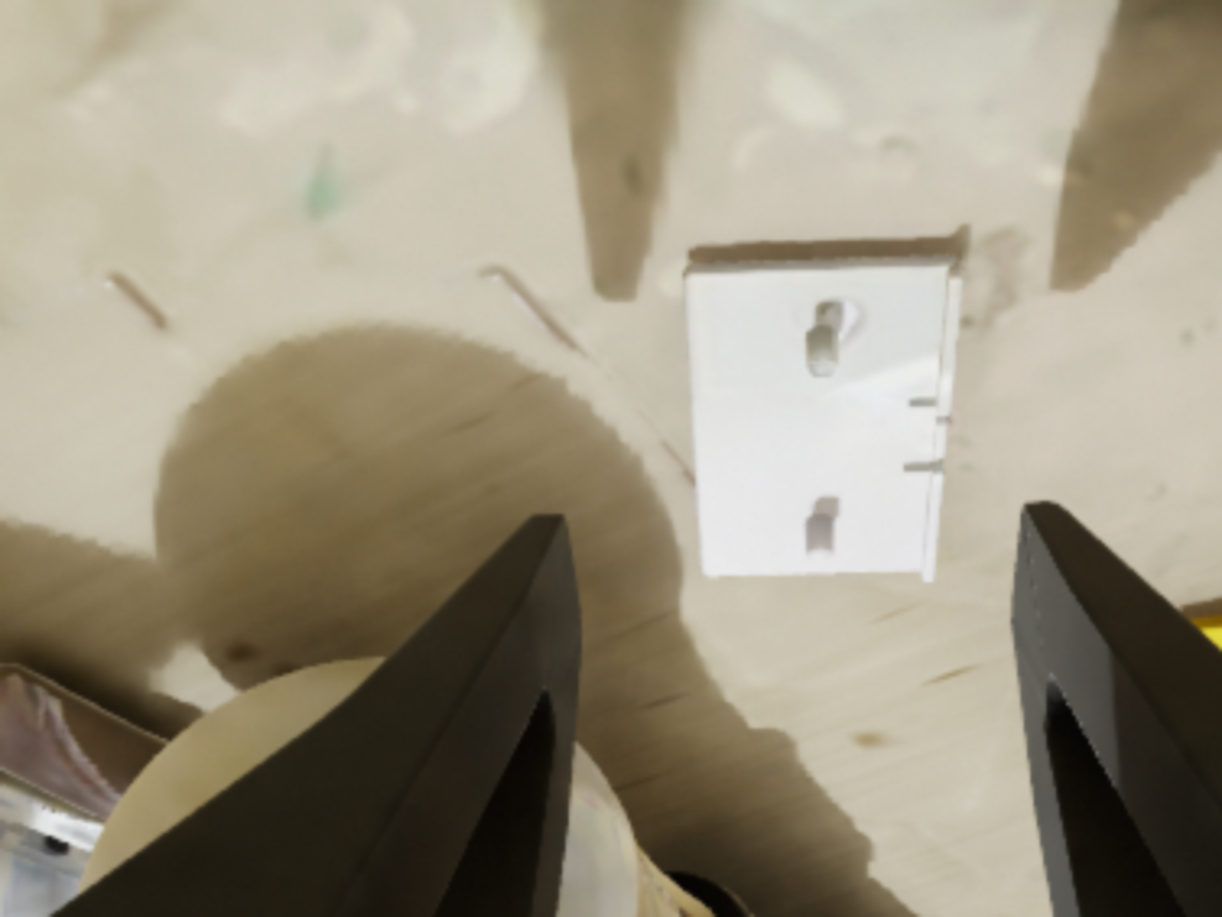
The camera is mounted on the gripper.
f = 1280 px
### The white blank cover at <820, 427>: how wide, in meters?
approximately 0.025 meters

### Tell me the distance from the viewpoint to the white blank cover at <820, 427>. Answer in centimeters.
approximately 12.9 centimeters

